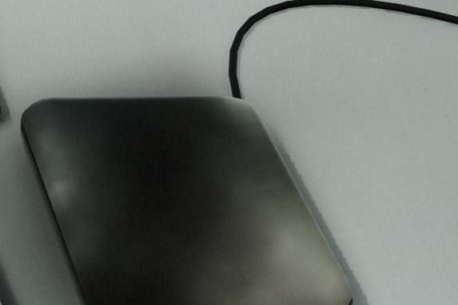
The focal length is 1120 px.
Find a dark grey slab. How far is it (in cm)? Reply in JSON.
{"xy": [189, 243], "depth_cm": 37.7}
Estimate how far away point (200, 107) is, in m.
0.428
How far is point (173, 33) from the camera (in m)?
0.498
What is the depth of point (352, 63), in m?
0.482
